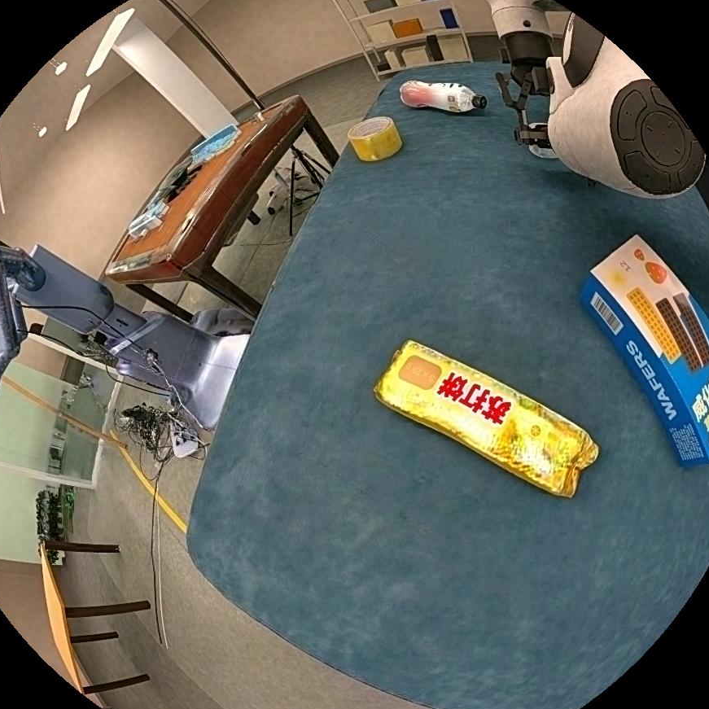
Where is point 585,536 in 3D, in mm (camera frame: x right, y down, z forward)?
(209, 158, 163)

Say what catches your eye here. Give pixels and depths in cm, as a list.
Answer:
- snack package (534, 456): 17.5 cm
- cookie box (623, 299): 17.4 cm

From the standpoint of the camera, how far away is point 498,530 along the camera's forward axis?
20.1cm

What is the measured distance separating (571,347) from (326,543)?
316 mm

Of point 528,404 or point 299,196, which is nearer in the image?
point 528,404

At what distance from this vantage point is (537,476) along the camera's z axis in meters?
0.170

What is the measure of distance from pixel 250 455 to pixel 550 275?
0.414 metres

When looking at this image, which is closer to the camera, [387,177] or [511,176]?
[511,176]

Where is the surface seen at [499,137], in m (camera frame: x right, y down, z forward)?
(0.259, -0.381, 0.366)

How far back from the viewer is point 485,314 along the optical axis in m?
0.280

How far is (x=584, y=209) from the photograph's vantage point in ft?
0.869

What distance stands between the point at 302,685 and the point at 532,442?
158.7 centimetres

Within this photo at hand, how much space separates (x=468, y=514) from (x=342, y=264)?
0.335 metres

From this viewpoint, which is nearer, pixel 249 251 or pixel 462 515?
pixel 462 515

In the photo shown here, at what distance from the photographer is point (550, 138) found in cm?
18.8

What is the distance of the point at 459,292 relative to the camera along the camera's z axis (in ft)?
0.986

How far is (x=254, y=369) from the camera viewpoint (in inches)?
14.97

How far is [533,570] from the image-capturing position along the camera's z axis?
0.171 m
